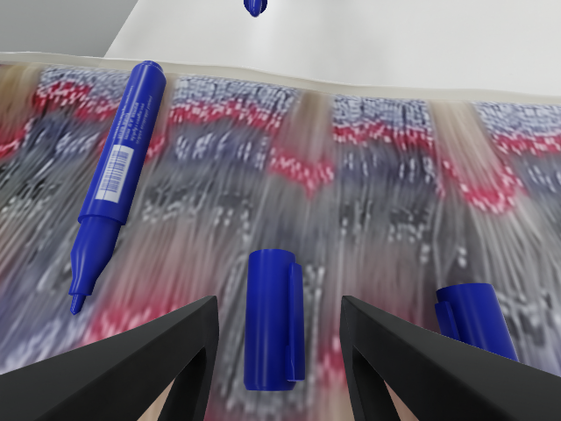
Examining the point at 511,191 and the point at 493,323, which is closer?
the point at 493,323

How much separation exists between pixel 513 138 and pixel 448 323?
0.361 feet

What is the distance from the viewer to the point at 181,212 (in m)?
0.12

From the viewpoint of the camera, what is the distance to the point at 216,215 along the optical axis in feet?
0.38

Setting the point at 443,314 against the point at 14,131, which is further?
the point at 14,131

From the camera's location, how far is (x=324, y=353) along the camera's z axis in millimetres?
94

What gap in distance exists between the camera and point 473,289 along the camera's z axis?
9.1 cm

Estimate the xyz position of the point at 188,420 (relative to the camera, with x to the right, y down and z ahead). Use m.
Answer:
(-0.020, 0.044, 0.062)

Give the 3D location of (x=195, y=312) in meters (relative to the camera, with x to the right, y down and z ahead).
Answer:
(-0.018, 0.022, 0.064)

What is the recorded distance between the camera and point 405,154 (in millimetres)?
137

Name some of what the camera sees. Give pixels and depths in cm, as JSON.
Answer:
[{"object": "blue marker", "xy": [114, 205], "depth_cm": 10.8}]

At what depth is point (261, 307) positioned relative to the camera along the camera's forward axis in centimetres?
8.9

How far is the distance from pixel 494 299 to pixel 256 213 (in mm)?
84

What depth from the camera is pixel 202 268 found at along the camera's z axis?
104mm

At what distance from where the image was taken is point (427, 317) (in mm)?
100

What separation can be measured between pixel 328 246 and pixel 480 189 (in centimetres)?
7.4

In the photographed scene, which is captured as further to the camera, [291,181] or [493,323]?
[291,181]

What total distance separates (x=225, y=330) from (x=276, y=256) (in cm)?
2.9
